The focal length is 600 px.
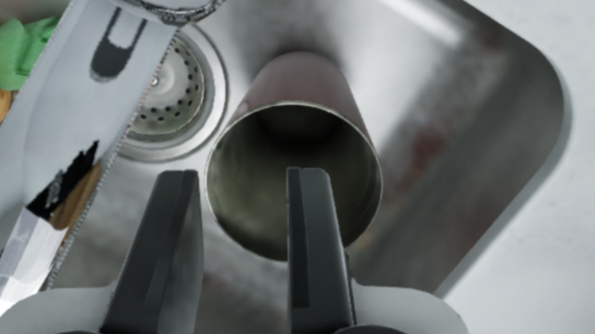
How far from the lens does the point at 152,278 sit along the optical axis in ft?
0.225

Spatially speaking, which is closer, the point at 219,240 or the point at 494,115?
the point at 494,115

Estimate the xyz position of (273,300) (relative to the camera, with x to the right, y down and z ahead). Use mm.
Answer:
(-19, 106, 475)

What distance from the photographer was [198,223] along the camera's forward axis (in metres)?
0.096

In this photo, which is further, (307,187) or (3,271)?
(3,271)

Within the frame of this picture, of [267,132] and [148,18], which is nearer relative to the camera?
[148,18]

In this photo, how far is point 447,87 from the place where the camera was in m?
0.413

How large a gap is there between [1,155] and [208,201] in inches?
6.72

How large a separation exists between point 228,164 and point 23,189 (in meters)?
0.205

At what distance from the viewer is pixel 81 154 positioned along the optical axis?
133 millimetres

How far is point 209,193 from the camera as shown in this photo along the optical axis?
0.984 ft

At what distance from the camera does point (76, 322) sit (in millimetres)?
66

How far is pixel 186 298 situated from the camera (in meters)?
0.083

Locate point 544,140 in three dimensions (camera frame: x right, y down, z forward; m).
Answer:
(0.126, -0.014, 0.313)

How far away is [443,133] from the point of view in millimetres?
416

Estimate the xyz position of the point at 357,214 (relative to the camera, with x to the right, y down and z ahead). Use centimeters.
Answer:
(3.1, 2.5, 31.9)

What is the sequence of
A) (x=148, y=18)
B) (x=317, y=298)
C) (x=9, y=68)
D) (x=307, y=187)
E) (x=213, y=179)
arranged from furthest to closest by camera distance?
(x=9, y=68) > (x=213, y=179) > (x=148, y=18) > (x=307, y=187) > (x=317, y=298)

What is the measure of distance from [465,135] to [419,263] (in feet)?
0.300

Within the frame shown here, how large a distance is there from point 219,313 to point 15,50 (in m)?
0.228

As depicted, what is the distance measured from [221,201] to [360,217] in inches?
2.88

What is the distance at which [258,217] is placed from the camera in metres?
0.334

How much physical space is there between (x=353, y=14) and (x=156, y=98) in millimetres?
162

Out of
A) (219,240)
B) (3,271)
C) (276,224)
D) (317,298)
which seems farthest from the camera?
(219,240)
